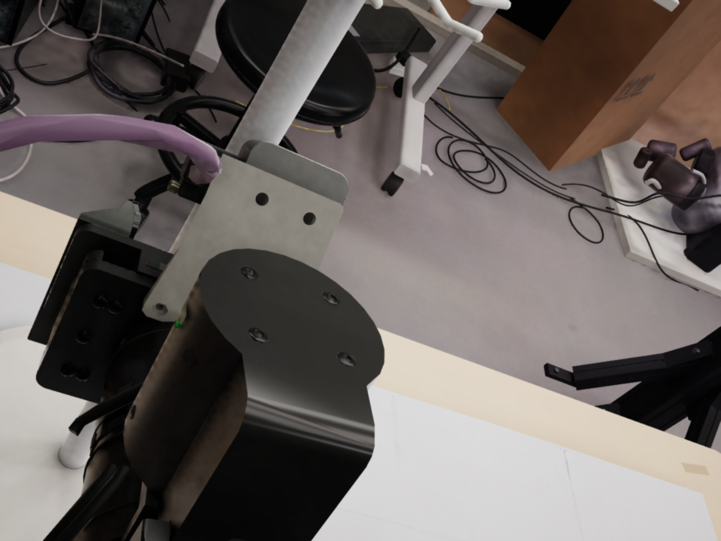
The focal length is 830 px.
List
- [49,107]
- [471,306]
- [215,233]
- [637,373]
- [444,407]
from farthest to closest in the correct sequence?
1. [471,306]
2. [637,373]
3. [49,107]
4. [444,407]
5. [215,233]

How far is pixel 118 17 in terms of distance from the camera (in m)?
1.852

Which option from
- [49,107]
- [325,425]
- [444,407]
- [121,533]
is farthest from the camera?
[49,107]

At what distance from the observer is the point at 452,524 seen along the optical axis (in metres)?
0.701

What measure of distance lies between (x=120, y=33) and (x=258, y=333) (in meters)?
1.831

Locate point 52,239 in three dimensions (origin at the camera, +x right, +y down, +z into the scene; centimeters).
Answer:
(-25.6, -2.6, 69.2)

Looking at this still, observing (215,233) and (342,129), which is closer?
(215,233)

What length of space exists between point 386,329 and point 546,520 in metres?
1.059

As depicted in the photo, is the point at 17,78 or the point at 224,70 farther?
the point at 224,70

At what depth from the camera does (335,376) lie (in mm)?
217

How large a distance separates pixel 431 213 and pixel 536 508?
144.0 centimetres

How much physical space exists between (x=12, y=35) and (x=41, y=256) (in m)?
1.221

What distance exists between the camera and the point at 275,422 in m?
0.195

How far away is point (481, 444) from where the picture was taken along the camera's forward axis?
779 millimetres

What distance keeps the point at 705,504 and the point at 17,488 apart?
28.11 inches

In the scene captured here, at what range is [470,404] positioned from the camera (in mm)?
836

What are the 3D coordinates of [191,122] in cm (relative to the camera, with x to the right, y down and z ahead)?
(-33.3, -29.1, 163.7)

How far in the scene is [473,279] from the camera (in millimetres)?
2080

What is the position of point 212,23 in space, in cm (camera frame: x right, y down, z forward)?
(-34.8, -58.2, 195.9)

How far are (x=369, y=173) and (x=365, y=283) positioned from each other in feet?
1.251

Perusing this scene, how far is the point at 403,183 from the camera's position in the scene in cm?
217.5

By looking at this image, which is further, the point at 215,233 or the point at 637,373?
the point at 637,373

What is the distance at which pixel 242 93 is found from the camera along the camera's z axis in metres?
2.051
